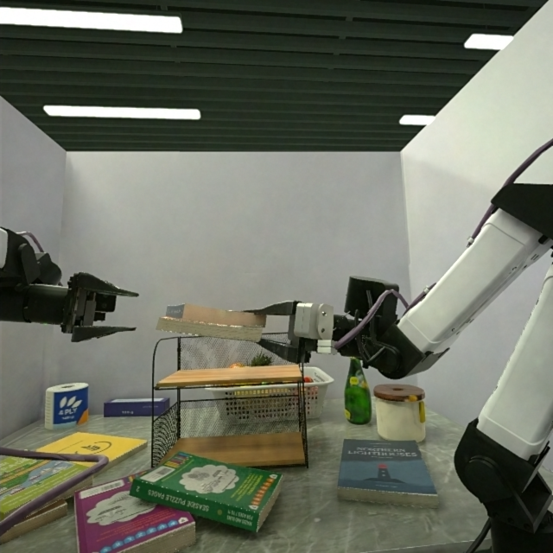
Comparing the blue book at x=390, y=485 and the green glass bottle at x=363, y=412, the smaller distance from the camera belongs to the blue book.
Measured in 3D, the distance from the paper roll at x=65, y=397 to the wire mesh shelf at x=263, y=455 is 0.62m.
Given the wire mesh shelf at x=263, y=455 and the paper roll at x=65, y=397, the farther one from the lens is the paper roll.
